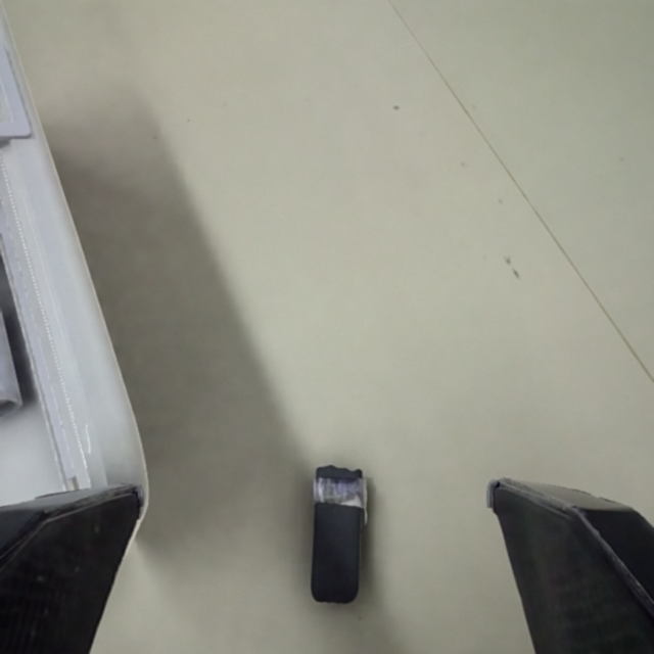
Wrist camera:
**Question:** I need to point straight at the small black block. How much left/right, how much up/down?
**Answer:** 0.3cm to the right and 4.9cm down

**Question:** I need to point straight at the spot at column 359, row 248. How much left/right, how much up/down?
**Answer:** 1.5cm to the right and 2.8cm up

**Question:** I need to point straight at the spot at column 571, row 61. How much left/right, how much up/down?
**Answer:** 11.8cm to the right and 11.2cm up

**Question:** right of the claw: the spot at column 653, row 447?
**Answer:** yep

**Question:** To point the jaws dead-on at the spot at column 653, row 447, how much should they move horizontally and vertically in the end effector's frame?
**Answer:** 11.7cm to the right and 3.7cm down

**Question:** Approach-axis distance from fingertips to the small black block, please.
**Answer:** approx. 7.3cm

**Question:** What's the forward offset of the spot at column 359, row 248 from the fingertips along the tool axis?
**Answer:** approx. 14.4cm

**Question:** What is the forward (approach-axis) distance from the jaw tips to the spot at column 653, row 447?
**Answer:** approx. 9.6cm

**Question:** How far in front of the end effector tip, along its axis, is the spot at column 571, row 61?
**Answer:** approx. 19.8cm

